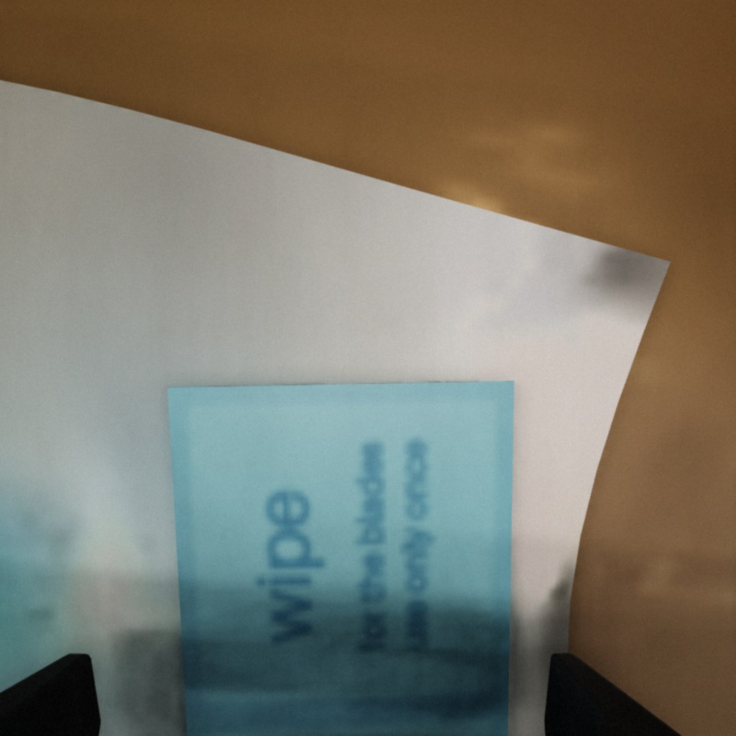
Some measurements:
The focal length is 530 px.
Operator: Is pixel (7, 542) sitting left or right of the fingertips?
Robot: left
Operator: Ignoring left-right and up-down, how far ahead of the fingers along the gripper's pointing direction is pixel (476, 492) in cm?
Robot: 0.9 cm
Operator: If I want the fingers aimed exactly at pixel (476, 492), how do I shift them without going forward in cm?
Robot: right by 2.3 cm, up by 2.7 cm
Operator: Fingertips: closer than 5 cm to pixel (295, 243)? Yes or no?
Robot: no
Operator: In the hand cam, gripper up or down to aim squarely at pixel (7, 542)?
Robot: up
